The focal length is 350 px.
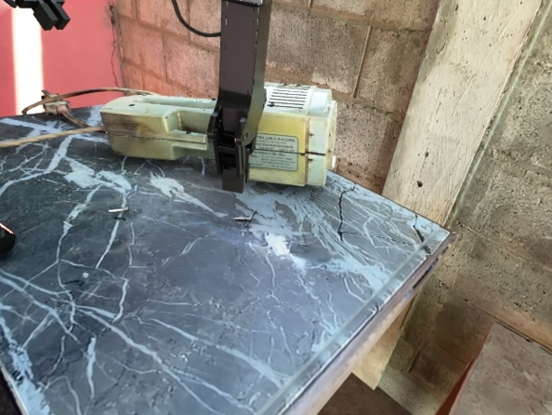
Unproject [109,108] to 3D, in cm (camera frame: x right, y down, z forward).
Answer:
(-17.2, -10.5, 38.3)

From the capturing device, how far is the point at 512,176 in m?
0.74

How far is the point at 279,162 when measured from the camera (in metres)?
0.36

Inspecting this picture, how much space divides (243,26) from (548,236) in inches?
32.66

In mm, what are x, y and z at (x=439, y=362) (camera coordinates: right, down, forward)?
(511, 478, 1057)

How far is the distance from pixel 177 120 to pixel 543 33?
2.319ft

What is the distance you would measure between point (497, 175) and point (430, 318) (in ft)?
1.59

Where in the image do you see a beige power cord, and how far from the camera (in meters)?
[47, 99], 0.469 meters

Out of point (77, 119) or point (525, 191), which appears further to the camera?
point (525, 191)

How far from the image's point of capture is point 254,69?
23.1 cm

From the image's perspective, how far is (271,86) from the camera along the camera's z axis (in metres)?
0.36

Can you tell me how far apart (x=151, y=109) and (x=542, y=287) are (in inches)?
35.42

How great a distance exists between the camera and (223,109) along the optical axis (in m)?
0.25

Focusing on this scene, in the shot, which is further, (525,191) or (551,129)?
(525,191)

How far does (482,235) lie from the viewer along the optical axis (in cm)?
83.4

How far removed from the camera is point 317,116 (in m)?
0.33

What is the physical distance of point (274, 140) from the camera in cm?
34.9
